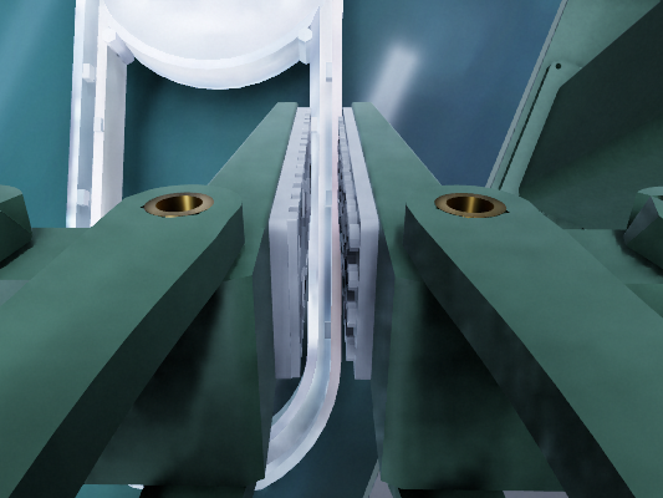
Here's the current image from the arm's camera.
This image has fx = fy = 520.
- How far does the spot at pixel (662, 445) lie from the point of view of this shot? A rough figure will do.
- 2 centimeters
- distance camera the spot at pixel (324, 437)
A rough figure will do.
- 15 centimeters
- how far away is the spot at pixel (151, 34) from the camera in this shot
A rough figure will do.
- 13 centimeters
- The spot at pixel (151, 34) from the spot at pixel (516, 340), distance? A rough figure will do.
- 13 centimeters
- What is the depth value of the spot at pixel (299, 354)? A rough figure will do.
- 6 centimeters
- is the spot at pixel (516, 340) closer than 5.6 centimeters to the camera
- Yes
